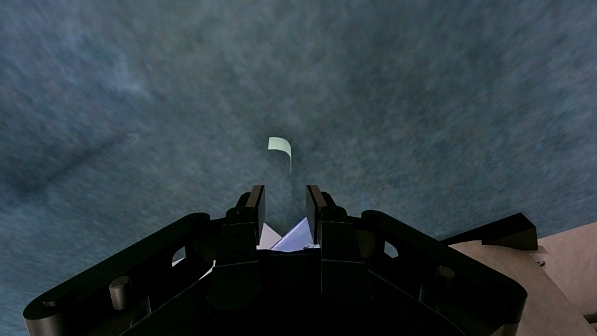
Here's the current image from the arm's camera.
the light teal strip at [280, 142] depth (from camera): 17.4 cm
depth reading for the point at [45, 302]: 5.7 cm
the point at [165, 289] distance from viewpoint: 8.4 cm
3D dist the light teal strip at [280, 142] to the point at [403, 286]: 11.7 cm
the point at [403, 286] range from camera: 9.1 cm
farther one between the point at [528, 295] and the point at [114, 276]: The point at [528, 295]
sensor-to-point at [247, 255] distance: 7.1 cm
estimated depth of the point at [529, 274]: 22.6 cm
